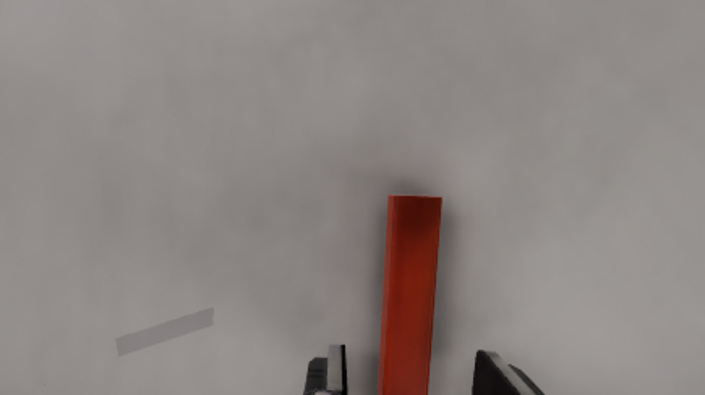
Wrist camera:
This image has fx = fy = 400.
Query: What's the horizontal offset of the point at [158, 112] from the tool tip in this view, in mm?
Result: Measured left/right from the fingertips, the point at [158, 112] sits 100 millimetres left.
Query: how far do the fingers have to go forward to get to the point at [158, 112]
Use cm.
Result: Ignoring sideways offset, the point at [158, 112] is ahead of the fingertips along the approach axis by 1.4 centimetres.
